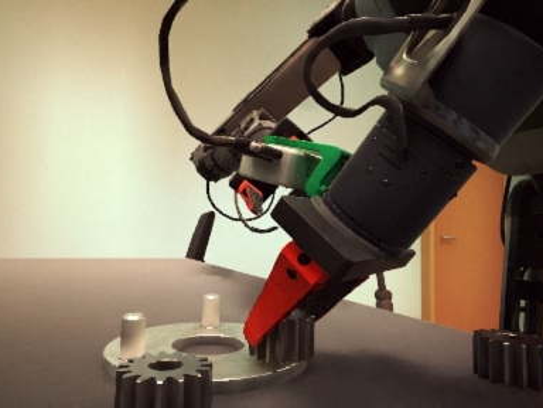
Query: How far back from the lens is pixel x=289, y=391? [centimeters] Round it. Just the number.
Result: 21
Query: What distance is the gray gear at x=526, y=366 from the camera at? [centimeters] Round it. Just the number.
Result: 23
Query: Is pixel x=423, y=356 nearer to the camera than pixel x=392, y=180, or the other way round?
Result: pixel x=392, y=180
